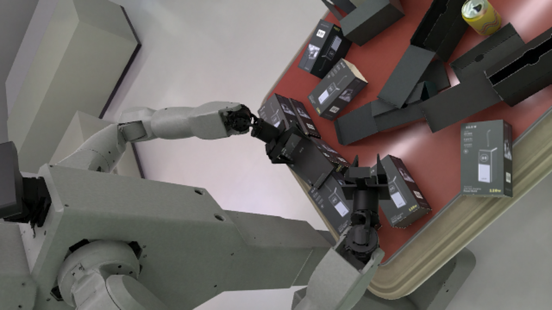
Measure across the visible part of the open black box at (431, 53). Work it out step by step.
Physical size ≈ 11.0 cm
Edge pixels: (409, 41), (444, 61)
Size in pixels = √((444 − 409)² + (61 − 41)²) = 40 px
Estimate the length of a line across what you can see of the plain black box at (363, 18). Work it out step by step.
Physical size ≈ 13.7 cm
Edge pixels: (363, 2), (363, 44)
Size in pixels = 44 − 2 = 42 px
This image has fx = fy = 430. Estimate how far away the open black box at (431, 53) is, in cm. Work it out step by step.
Distance from the camera = focal length × physical size / size in pixels = 430 × 11.0 / 40 = 118.2 cm
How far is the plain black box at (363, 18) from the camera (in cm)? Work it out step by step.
Distance from the camera = focal length × physical size / size in pixels = 430 × 13.7 / 42 = 140.3 cm
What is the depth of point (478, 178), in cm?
103.5
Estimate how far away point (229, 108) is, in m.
1.24
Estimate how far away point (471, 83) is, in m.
1.08
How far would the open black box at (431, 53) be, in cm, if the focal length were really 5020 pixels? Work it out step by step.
Distance from the camera = focal length × physical size / size in pixels = 5020 × 11.0 / 40 = 1380.5 cm
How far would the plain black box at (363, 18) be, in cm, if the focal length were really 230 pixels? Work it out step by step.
Distance from the camera = focal length × physical size / size in pixels = 230 × 13.7 / 42 = 75.0 cm
